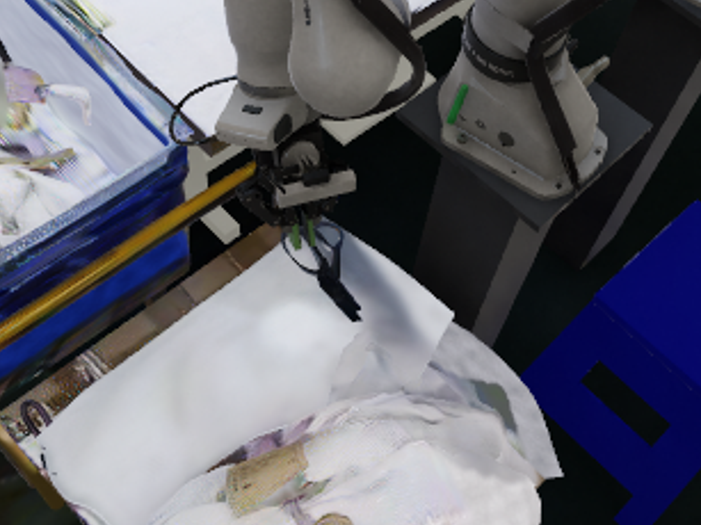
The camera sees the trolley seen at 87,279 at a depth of 106.6 cm.
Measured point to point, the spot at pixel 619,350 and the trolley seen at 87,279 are 80.1 cm apart.
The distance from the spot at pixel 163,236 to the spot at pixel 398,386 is 35.4 cm.
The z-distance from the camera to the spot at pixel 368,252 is 126.5 cm.
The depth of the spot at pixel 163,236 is 111.0 cm.
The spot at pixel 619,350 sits 136.1 cm from the camera.
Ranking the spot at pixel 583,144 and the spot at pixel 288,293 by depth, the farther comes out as the spot at pixel 288,293.
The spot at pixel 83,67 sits 116.6 cm from the camera.
